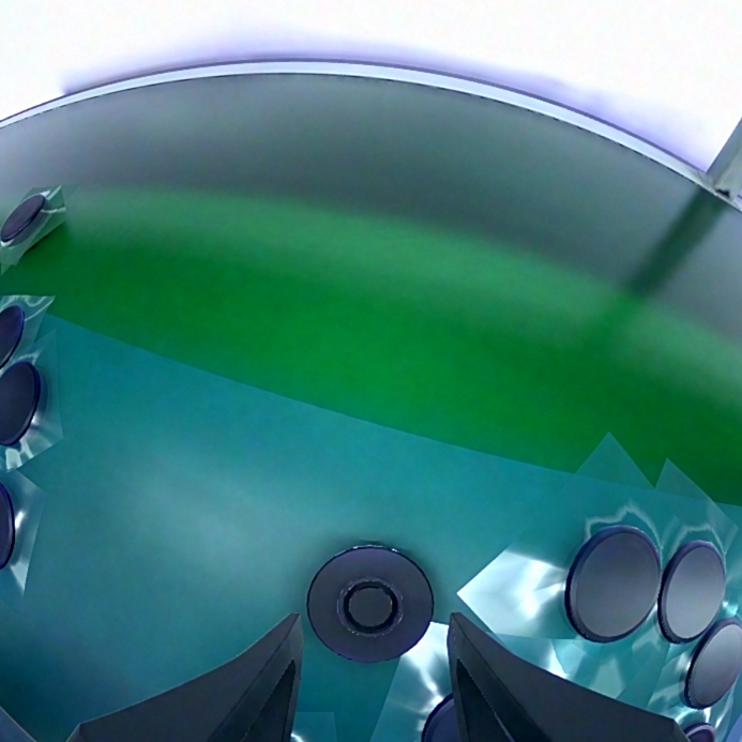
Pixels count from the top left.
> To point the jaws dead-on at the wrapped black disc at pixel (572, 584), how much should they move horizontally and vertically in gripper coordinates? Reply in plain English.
Move the gripper 4 inches to the right and 1 inch down.
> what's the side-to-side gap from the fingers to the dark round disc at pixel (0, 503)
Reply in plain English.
9 inches to the left, more or less.
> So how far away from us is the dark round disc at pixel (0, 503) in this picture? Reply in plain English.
Close to 6 inches.
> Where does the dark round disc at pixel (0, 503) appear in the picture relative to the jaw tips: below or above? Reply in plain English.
In the picture, the dark round disc at pixel (0, 503) is above the jaw tips.
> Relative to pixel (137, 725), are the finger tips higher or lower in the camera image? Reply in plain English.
The finger tips are higher in the camera image.
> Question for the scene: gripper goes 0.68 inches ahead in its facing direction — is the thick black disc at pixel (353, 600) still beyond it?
yes
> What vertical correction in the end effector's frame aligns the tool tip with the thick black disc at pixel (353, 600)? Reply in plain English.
You'd move 1 inch down.
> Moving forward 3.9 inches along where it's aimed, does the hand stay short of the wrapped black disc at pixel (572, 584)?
no
